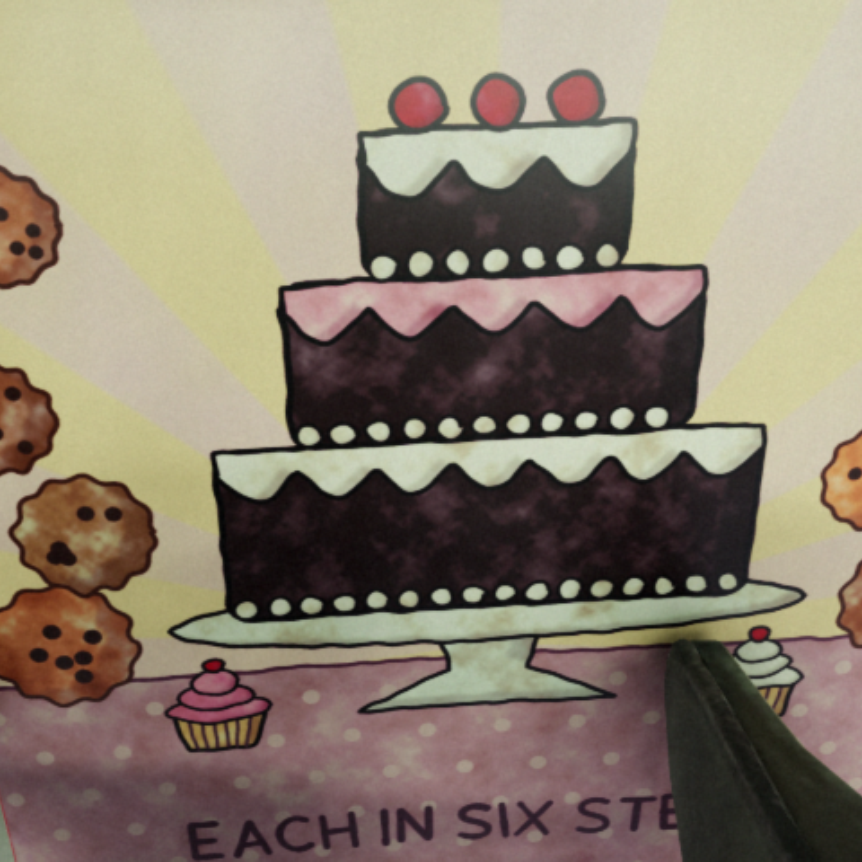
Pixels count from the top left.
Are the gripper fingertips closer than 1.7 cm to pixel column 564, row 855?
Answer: No
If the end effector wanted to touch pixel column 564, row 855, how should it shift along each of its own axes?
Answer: Right by 3.3 cm, down by 2.6 cm and forward by 0.6 cm
